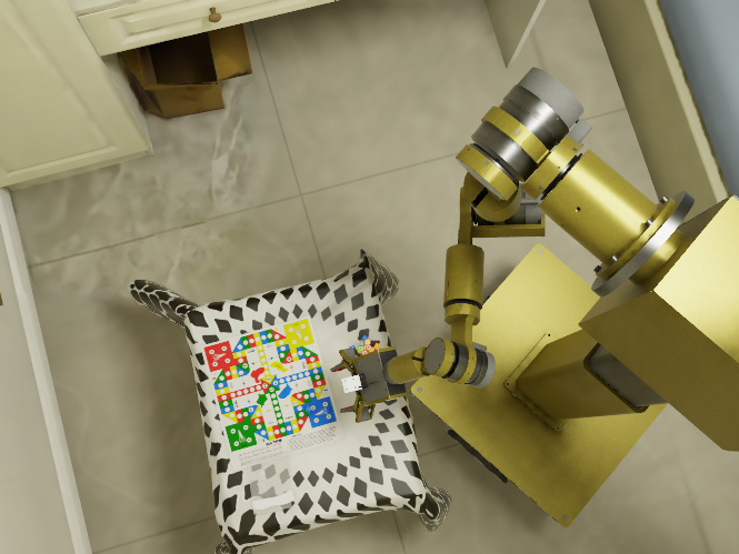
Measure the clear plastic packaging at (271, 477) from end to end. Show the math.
Actual span ≈ 8.8 cm
Opposite edges: (267, 455), (275, 497)
Span in pixels = sqrt((275 - 267)^2 + (497 - 455)^2) = 43 px
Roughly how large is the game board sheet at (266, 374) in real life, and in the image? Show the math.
Actual span ≈ 25.7 cm
Opposite edges: (254, 331), (287, 448)
Span in pixels = sqrt((287 - 254)^2 + (448 - 331)^2) = 122 px
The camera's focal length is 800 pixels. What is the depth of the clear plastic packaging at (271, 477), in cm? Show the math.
Distance = focal length * actual span / span in pixels = 800 * 8.8 / 43 = 163.7 cm
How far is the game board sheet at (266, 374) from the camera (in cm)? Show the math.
Distance = focal length * actual span / span in pixels = 800 * 25.7 / 122 = 168.5 cm
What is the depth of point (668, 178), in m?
2.246
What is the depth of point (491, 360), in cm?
131.5
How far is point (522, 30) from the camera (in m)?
2.166
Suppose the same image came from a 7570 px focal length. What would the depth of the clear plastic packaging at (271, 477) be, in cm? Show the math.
Distance = focal length * actual span / span in pixels = 7570 * 8.8 / 43 = 1549.2 cm
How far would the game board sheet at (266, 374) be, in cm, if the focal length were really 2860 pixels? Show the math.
Distance = focal length * actual span / span in pixels = 2860 * 25.7 / 122 = 602.5 cm
